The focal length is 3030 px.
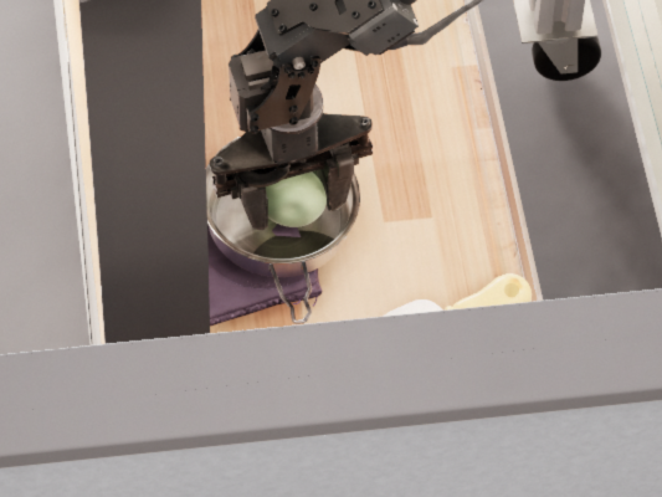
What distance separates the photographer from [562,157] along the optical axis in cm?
258.6

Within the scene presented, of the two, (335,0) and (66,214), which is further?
(66,214)

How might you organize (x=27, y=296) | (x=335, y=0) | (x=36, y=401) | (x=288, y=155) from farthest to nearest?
(x=27, y=296) > (x=288, y=155) > (x=335, y=0) > (x=36, y=401)

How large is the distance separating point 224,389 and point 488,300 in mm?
326

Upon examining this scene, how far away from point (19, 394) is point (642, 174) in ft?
3.63

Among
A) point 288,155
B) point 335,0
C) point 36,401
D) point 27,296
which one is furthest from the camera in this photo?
point 27,296

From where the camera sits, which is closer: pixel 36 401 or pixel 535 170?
pixel 36 401

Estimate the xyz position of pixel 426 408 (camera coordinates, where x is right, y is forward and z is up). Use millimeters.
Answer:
(49, 1565, -82)

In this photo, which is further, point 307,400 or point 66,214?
point 66,214

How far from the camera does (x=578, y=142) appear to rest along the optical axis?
2595 millimetres

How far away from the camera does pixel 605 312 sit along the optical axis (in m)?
1.60

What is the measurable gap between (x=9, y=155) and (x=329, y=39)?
0.90 metres

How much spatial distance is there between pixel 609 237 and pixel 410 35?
2.762ft

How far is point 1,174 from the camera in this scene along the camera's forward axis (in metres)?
2.56

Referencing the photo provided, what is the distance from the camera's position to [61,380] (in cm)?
157.0

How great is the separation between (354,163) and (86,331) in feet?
2.21

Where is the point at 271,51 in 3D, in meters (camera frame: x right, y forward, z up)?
(-0.034, 1.718, 0.111)

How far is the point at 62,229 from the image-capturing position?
2.53 meters

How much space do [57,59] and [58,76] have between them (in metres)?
0.02

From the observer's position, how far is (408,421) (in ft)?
5.15

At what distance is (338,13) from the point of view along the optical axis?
1.70 metres

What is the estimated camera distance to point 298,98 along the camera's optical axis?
174.8 centimetres

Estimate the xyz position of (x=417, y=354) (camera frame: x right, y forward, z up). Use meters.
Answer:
(0.045, 1.584, -0.055)
